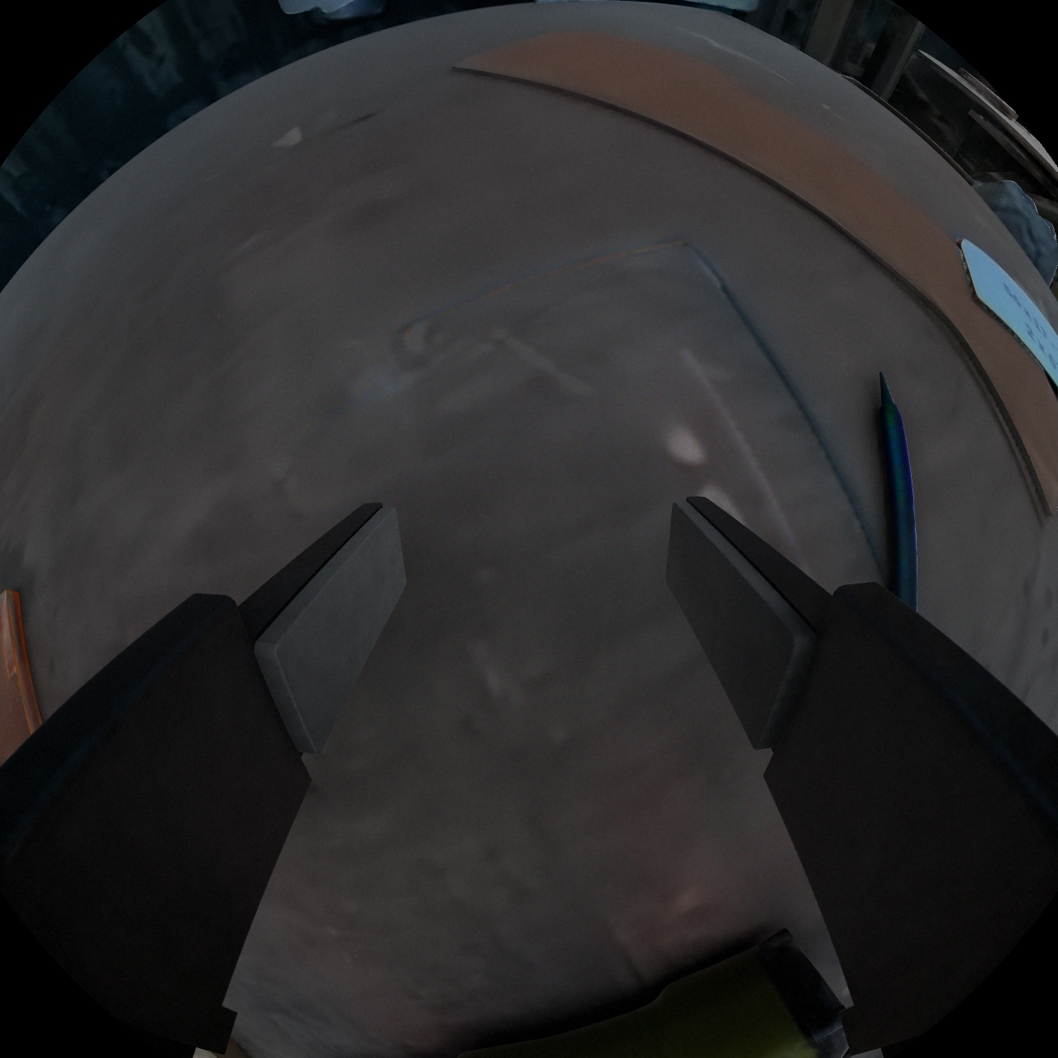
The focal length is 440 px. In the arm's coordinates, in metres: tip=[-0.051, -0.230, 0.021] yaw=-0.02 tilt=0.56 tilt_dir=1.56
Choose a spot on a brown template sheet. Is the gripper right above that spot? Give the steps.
Brown template sheet: pixel (693, 108)
Going straight down, the gripper lands at: (537, 572)
Error right in the picture ≈ 0.118 m
Error up in the picture ≈ 0.314 m
Picture right, in the arm's axes = (cos(yaw), sin(yaw)) = (cos(-0.02), sin(-0.02)) = (1.000, -0.020)
Picture up, in the arm's axes = (-sin(yaw), cos(yaw)) = (0.020, 1.000)
Move = error right × picture right + error up × picture up = 0.118 × (1.000, -0.020) + 0.314 × (0.020, 1.000) = (0.124, 0.312) m
New position = tip + move = (-0.051, -0.230) + (0.124, 0.312) = (0.073, 0.082) m
Length of the move = √(0.124² + 0.312²) = 0.336 m
Lined up (within 0.02 m)? 0.336 ≥ 0.02, so no
